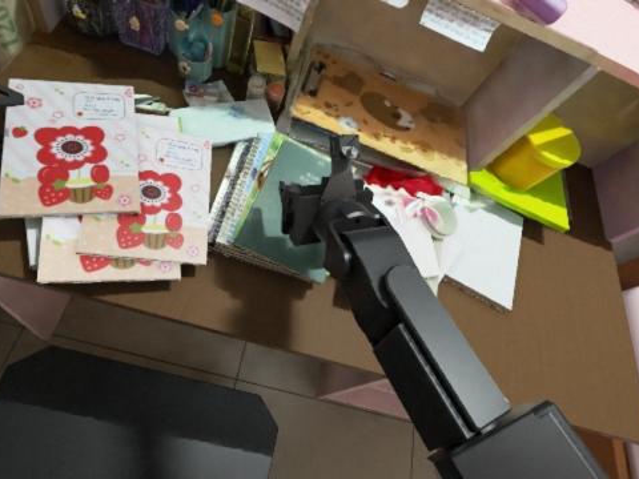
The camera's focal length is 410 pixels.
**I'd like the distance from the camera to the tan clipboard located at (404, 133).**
74.5 cm

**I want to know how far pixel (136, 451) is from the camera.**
85.6 cm

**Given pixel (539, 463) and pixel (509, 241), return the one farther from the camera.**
pixel (509, 241)

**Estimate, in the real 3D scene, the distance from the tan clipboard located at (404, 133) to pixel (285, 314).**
39.4 cm

